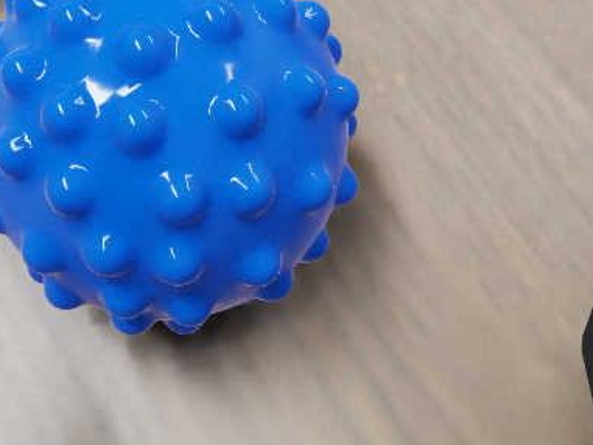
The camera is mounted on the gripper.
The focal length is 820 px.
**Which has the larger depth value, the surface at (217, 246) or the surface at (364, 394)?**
The surface at (364, 394)

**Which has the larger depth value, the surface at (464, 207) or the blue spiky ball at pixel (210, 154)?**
The surface at (464, 207)

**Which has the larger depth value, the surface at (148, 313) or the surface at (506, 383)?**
The surface at (506, 383)

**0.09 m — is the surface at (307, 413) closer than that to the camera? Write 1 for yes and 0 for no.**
0

